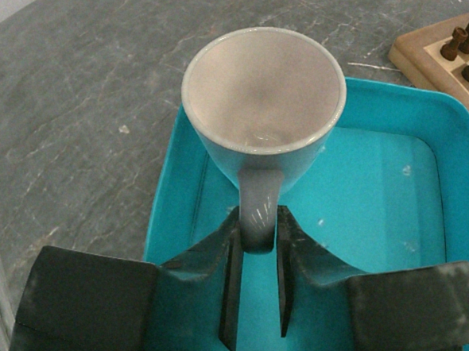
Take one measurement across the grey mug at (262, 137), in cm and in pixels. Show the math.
True size ≈ 6.4 cm
Opposite edges: (181, 96), (313, 163)
Apparent size = √((313 - 181)² + (163 - 96)²) = 148 px
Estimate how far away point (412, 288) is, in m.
0.03
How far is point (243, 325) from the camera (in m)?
0.16
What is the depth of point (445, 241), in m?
0.18
